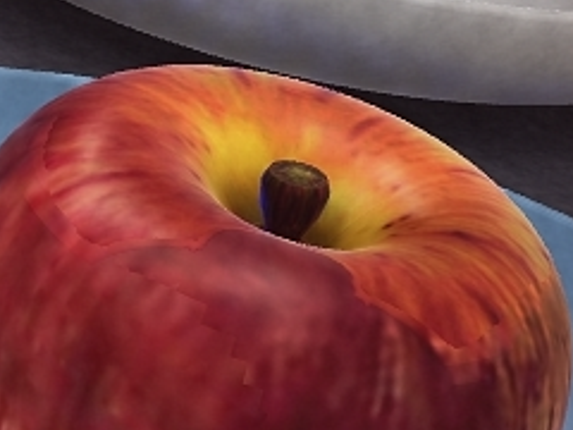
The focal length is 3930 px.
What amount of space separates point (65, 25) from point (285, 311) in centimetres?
22.4

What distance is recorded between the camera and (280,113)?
0.449 metres

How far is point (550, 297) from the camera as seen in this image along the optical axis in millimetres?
437

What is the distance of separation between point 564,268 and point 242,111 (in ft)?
0.331

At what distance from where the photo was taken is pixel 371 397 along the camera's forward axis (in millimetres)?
414

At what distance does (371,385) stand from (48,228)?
39 millimetres

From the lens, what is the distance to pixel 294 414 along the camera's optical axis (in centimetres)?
41.2

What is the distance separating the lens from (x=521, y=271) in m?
0.435

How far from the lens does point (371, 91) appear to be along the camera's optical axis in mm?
636

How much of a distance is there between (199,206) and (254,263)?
0.036 feet

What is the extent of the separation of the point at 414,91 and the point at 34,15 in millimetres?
64

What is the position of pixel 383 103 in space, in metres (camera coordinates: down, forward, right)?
(-0.018, 0.633, 0.016)

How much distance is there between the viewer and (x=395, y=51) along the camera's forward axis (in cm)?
60.2

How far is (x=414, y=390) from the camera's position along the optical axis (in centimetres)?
41.6

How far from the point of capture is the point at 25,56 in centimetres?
61.6

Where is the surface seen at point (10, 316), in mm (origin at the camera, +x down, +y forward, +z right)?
(11, 422, -30)

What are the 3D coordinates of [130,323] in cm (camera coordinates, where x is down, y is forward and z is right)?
(1.1, 41.4, -1.6)

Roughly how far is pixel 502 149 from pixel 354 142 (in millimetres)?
181
